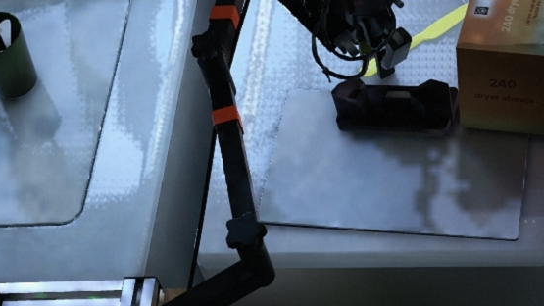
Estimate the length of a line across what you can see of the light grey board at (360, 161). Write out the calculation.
Physical span: about 29.5 cm
Opposite edges: (271, 155), (525, 173)
Apparent span = sqrt((525 - 271)^2 + (173 - 155)^2) = 255 px
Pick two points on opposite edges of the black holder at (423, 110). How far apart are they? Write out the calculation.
Physical span: about 14.2 cm
Opposite edges: (335, 107), (456, 108)
Apparent span = sqrt((456 - 335)^2 + (108 - 107)^2) = 121 px
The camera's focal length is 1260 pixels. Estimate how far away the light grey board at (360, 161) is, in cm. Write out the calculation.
Distance from the camera = focal length * physical span / apparent span = 1260 * 29.5 / 255 = 145.8 cm
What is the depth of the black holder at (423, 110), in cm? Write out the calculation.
Distance from the camera = focal length * physical span / apparent span = 1260 * 14.2 / 121 = 147.9 cm
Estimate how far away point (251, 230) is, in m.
0.960
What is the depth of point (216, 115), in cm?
106.8
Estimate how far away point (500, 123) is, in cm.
144.2
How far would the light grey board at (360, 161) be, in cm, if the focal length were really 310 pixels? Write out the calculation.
Distance from the camera = focal length * physical span / apparent span = 310 * 29.5 / 255 = 35.9 cm
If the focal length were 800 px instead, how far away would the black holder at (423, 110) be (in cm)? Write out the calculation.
Distance from the camera = focal length * physical span / apparent span = 800 * 14.2 / 121 = 93.9 cm
